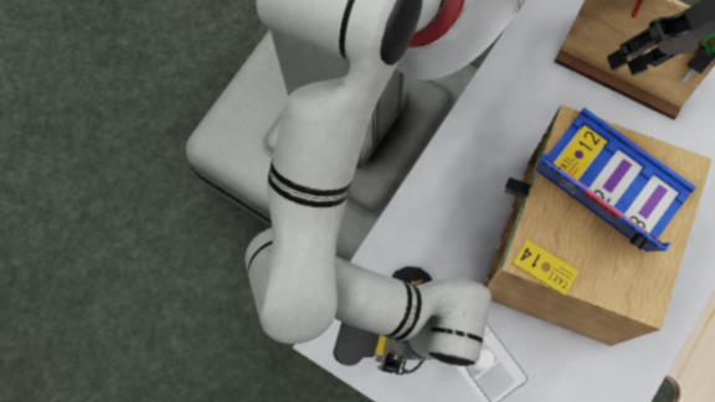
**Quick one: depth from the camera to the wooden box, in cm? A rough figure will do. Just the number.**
100

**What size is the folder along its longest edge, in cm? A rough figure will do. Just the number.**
18

